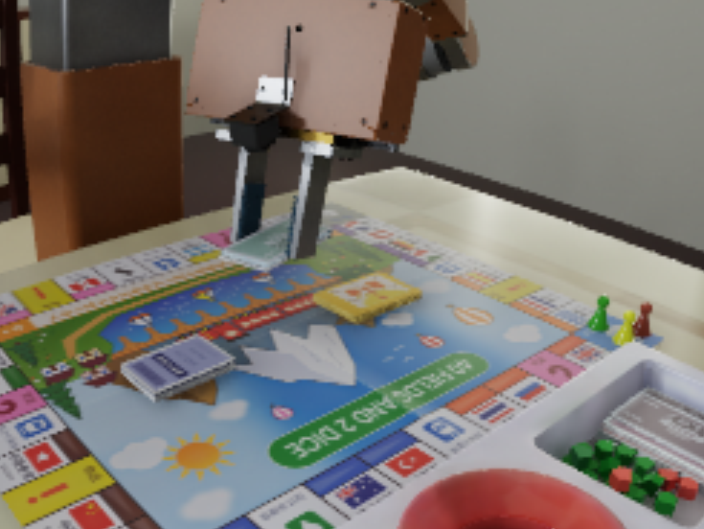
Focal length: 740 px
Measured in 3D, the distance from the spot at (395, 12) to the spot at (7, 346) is 33cm.
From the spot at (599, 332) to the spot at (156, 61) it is 50cm.
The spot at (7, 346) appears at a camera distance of 47cm.
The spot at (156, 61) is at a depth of 72cm.
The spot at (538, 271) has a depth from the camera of 63cm.
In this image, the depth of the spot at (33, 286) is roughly 56cm.
